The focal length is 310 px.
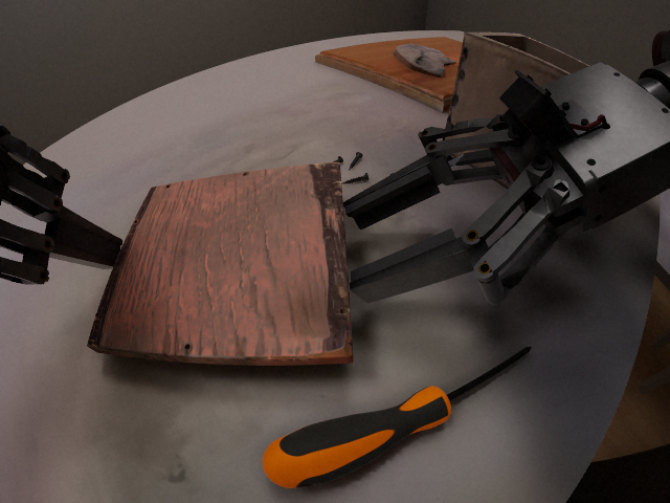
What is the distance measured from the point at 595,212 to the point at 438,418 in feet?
0.426

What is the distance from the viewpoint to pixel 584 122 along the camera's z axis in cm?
10.5

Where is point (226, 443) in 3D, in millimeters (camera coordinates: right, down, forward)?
(-60, 106, 139)

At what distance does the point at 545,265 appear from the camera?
212 millimetres

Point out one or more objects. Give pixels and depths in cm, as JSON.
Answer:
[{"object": "grey cloth rag", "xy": [406, 52], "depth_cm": 44.4}]

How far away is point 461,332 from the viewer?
180 millimetres

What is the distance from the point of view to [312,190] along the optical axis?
0.208 metres

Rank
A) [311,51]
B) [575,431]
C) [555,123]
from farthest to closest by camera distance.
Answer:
[311,51], [575,431], [555,123]

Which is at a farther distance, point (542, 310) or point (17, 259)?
point (17, 259)

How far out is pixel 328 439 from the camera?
119mm

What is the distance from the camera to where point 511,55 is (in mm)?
188

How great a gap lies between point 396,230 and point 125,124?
0.467 meters

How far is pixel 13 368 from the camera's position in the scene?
0.471 feet

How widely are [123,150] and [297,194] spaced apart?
1.025 feet

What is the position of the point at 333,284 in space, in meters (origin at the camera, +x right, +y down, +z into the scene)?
(-0.001, 0.018, 0.161)

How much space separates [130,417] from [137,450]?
2.2cm

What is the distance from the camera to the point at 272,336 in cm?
14.5
